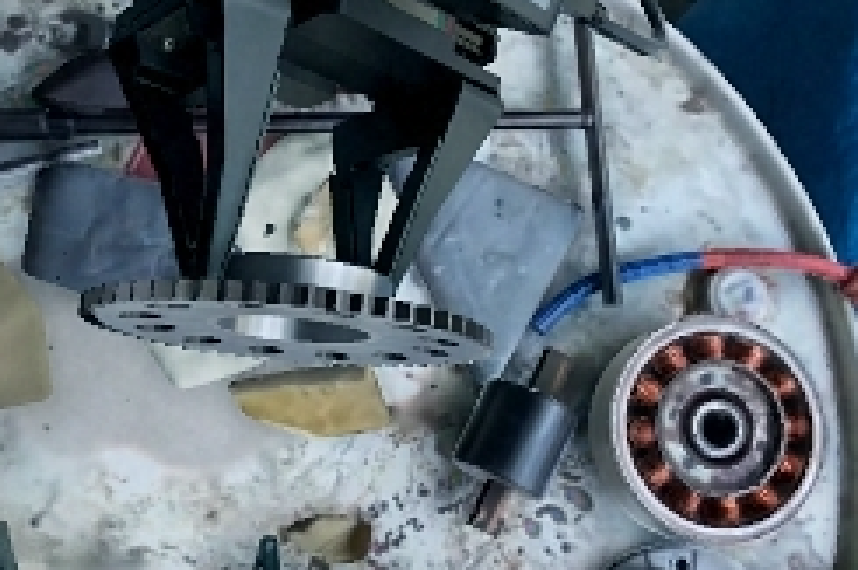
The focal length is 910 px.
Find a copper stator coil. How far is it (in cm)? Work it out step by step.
Location: (719, 442)
Endpoints: (589, 430), (826, 430)
Apparent size = 826 - 589 = 237 px
Real size ~ 11.3 cm
Distance from the camera = focal length * real size / apparent size = 910 * 11.3 / 237 = 43.4 cm
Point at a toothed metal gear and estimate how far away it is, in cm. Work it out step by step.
Location: (358, 309)
Endpoints: (91, 288), (486, 326)
Apparent size = sqrt((486 - 91)**2 + (326 - 288)**2) = 397 px
Real size ~ 10.2 cm
Distance from the camera = focal length * real size / apparent size = 910 * 10.2 / 397 = 23.4 cm
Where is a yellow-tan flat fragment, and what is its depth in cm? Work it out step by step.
Location: (323, 407)
Endpoints: (242, 410), (381, 395)
Apparent size = sqrt((381 - 242)**2 + (410 - 395)**2) = 140 px
Real size ~ 6.5 cm
Distance from the camera = focal length * real size / apparent size = 910 * 6.5 / 140 = 42.2 cm
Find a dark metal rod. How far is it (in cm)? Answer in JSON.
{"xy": [71, 152], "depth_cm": 41.4}
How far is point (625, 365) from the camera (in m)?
0.421
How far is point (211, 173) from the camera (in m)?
0.246
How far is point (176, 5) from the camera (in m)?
0.240
